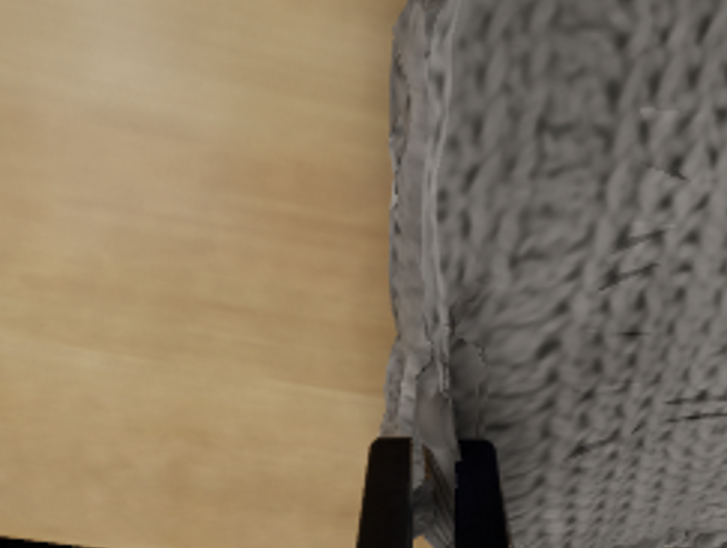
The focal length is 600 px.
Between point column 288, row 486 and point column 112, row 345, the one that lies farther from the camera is point column 288, row 486.
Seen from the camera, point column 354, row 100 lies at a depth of 97 mm.
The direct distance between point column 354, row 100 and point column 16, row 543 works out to 1842 mm.
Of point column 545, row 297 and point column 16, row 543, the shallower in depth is point column 545, row 297.
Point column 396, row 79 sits 89 mm from the camera.
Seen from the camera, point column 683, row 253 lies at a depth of 95 mm.
